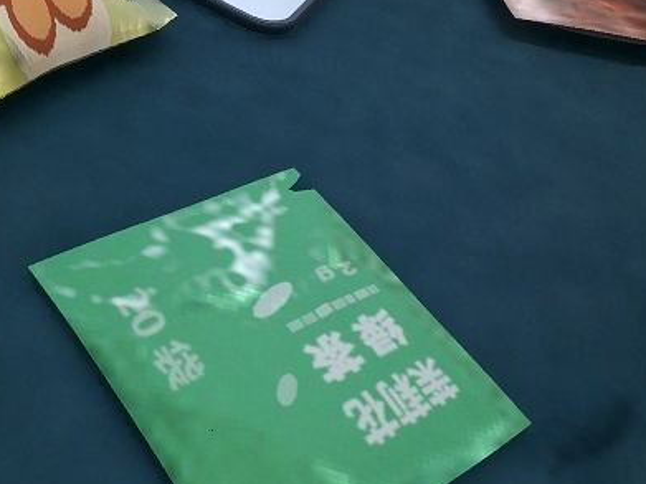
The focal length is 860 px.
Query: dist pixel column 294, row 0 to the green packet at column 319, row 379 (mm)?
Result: 171
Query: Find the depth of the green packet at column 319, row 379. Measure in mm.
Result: 205
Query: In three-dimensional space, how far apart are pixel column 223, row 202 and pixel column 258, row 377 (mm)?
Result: 60
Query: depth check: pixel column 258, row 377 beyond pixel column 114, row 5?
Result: no
